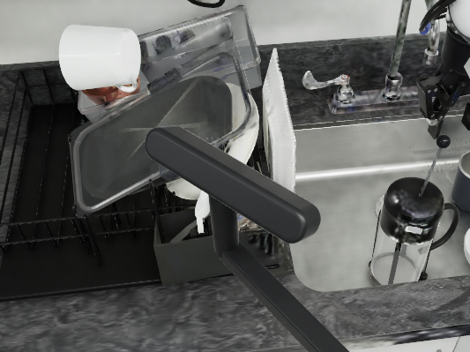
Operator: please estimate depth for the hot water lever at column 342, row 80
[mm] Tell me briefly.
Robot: Approximately 1277 millimetres.
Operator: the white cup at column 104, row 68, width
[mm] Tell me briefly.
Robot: Roughly 138 millimetres.
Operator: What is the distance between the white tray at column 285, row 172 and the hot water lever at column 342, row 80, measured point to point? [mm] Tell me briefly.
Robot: Close to 325 millimetres.
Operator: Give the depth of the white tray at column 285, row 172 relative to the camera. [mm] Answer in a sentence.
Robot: It's 1036 millimetres away.
